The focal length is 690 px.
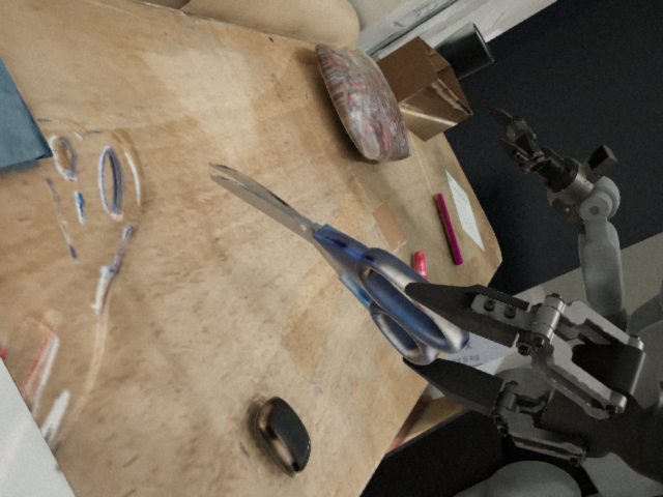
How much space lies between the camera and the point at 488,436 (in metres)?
1.124

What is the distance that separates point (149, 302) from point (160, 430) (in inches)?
3.28

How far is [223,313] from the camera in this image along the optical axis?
0.506 metres

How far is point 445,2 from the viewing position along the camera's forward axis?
52.04 inches

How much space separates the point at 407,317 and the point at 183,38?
0.394 m

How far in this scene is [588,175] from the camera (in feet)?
4.173

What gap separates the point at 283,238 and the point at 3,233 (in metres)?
0.300

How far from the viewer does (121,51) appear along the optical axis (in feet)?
1.785

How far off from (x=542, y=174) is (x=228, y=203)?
2.743ft

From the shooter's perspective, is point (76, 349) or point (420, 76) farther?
point (420, 76)

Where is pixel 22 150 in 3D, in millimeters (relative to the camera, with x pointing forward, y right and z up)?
(390, -174, 55)

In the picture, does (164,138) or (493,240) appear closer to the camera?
(164,138)

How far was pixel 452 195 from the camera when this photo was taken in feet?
4.265

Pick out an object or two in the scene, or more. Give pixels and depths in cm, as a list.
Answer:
- magenta marker (456,262): 108.8 cm
- blue-handled scissors (380,301): 39.2 cm
- small black case (290,455): 46.7 cm
- plastic package (378,133): 89.9 cm
- white shipping label (472,232): 130.4 cm

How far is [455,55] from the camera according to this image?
1340 millimetres

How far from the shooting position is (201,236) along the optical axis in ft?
1.724

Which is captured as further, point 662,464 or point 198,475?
point 198,475

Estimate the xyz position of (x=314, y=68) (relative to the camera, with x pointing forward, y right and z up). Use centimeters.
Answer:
(93.2, -2.3, 24.2)
